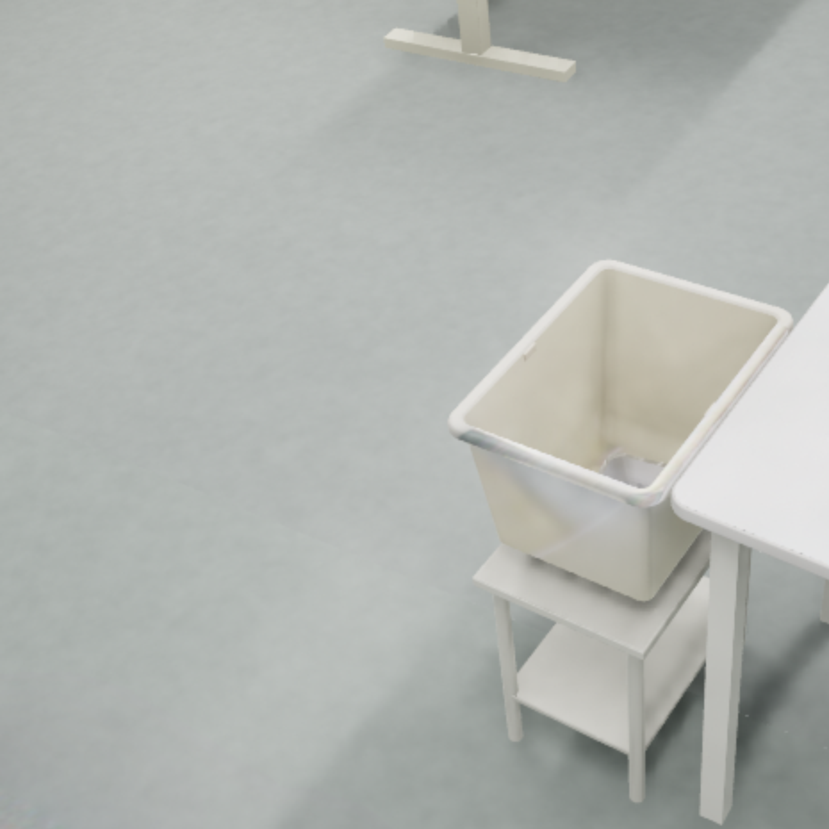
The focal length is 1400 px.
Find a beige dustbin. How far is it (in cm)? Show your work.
Position in the image: (678, 350)
Opposite edges: (537, 557), (665, 274)
Span in the image = √((665 - 537)² + (557 - 274)²) = 311 px
Real span ≈ 47.9 cm
Distance = focal length × real span / span in the image = 1400 × 47.9 / 311 = 215.6 cm
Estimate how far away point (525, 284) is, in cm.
344.3
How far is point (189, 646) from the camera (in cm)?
271.8
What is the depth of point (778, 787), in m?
2.330
